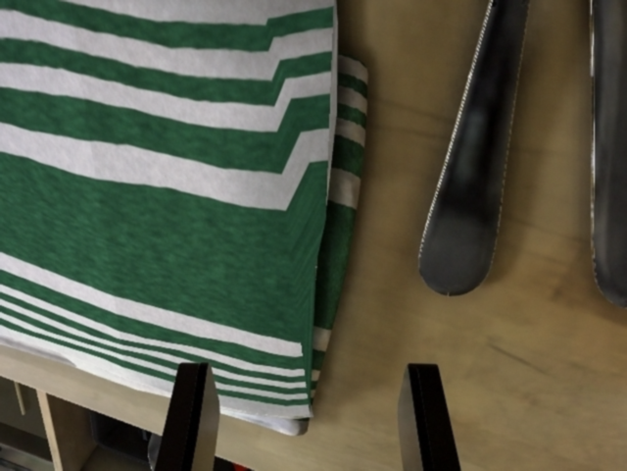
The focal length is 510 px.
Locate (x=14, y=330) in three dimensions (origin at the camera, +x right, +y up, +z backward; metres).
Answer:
(-0.137, -0.043, -0.233)

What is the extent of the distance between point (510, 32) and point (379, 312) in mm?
102

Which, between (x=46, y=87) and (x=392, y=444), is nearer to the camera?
(x=46, y=87)

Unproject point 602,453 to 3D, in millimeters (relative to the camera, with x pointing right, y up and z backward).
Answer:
(109, -83, -193)

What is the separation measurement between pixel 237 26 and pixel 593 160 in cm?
9.6

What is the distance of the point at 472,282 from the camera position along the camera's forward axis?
161 mm

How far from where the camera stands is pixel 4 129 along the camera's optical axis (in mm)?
166

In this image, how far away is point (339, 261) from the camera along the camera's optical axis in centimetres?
16.8

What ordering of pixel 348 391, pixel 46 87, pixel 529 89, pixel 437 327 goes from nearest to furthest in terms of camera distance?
pixel 529 89 → pixel 46 87 → pixel 437 327 → pixel 348 391

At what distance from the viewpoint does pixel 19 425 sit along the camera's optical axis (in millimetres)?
1457

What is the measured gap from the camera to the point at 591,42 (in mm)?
117

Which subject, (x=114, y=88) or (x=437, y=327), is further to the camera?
(x=437, y=327)

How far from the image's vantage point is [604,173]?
0.429 feet

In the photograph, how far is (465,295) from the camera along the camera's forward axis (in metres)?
0.169

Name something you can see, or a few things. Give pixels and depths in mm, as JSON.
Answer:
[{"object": "spoon", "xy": [469, 255], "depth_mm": 156}]

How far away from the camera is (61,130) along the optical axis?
157mm

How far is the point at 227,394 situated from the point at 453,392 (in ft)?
0.296

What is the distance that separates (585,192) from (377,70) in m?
0.066
